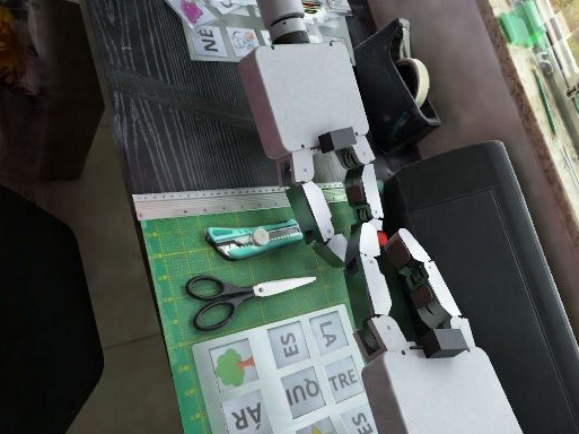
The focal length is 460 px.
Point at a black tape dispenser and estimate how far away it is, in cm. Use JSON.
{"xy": [402, 132], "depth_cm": 73.6}
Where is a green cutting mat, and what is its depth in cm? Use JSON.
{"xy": [178, 245], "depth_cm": 53.1}
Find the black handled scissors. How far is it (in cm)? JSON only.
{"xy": [225, 288], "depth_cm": 53.7}
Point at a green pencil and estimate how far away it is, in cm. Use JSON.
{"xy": [552, 132], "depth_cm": 67.0}
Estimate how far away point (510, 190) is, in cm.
66.1
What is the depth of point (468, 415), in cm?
45.0
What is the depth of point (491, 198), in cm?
65.4
